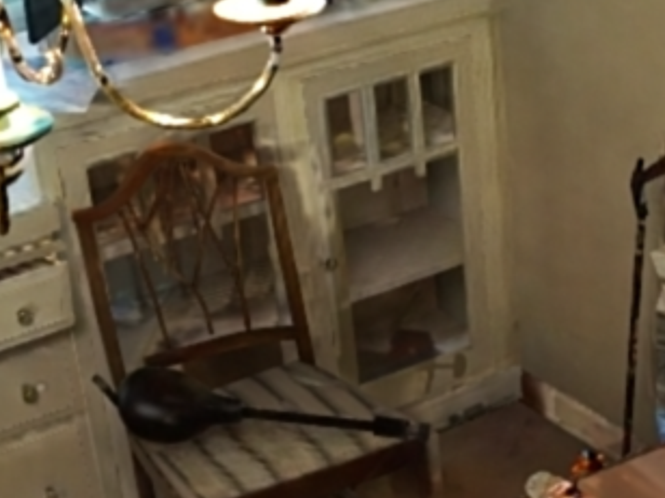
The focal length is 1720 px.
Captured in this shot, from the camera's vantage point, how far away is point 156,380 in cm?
331.4

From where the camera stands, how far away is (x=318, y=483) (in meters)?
3.273

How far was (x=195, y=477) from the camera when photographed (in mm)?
3240

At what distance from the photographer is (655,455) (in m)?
2.546

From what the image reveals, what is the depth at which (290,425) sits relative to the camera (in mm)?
3374

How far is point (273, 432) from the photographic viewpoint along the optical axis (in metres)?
3.356

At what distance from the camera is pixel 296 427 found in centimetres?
336.4

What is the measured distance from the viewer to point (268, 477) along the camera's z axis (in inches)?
127.22

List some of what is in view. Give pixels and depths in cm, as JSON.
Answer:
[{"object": "side chair", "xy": [288, 466], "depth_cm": 325.4}]
